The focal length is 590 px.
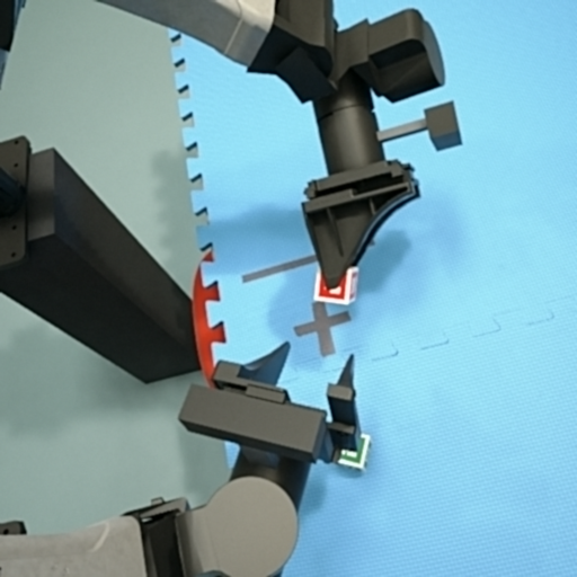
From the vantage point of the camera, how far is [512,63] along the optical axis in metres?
0.795

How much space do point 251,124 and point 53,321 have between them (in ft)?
1.440

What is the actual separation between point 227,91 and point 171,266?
57.1cm

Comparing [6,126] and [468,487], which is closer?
[468,487]

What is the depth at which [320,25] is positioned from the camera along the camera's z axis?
18.84 inches

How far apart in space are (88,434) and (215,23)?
3.297 feet

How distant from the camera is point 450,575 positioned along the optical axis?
0.563m

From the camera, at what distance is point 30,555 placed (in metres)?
0.306

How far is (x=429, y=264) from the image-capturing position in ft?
2.296

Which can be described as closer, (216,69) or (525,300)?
(525,300)

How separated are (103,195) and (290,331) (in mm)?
969

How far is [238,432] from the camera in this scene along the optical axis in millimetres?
370

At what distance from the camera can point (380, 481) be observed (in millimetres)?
611

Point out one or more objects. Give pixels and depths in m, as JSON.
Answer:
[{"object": "red cube", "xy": [343, 292], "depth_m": 0.558}]

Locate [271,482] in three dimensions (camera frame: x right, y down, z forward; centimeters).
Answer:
(-1.1, 11.7, 35.8)

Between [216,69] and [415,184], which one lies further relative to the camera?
[216,69]

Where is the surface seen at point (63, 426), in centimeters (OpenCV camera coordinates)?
(-48.0, 29.5, 126.6)

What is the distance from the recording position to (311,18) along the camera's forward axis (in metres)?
0.479
